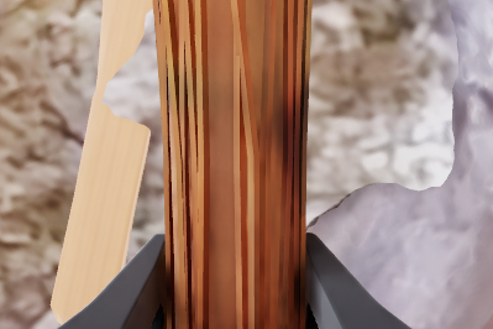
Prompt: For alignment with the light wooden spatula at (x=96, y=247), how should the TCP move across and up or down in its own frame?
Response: Move 5.3 centimeters left and 6.0 centimeters down.

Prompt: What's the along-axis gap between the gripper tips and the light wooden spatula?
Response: 6.8 centimeters along the approach axis.

